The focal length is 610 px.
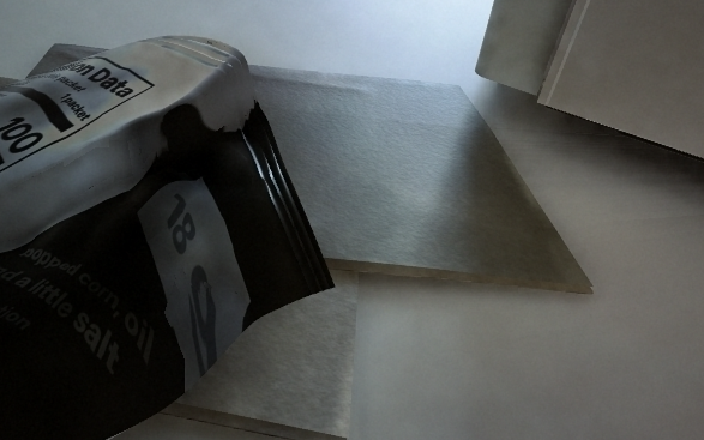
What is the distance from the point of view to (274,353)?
136mm

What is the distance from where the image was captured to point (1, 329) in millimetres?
81

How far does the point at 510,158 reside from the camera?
0.217 m

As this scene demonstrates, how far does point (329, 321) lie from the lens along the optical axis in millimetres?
145

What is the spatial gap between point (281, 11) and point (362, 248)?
0.545 feet

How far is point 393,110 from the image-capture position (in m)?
0.223

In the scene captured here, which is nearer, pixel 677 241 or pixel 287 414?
pixel 287 414

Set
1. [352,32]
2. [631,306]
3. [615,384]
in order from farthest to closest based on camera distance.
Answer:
[352,32], [631,306], [615,384]

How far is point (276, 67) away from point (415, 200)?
0.091m

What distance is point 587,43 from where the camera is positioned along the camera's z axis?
195 millimetres

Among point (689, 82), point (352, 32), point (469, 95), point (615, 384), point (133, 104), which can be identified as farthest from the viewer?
point (352, 32)

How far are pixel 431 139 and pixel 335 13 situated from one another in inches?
4.48

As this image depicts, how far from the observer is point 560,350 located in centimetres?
15.2

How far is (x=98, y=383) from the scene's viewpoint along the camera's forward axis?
0.081 metres

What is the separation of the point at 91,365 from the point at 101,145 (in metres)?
0.038

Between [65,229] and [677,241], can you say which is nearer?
[65,229]

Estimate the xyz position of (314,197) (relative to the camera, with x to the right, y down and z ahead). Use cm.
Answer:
(-1.1, -0.7, 17.6)

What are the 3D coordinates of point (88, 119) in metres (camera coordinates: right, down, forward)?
(-0.047, -0.018, 0.109)

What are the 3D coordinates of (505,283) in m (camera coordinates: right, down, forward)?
(0.042, 0.017, 0.164)

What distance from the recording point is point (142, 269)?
0.089 m

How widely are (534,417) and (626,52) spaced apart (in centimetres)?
12.2

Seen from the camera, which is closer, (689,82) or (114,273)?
(114,273)
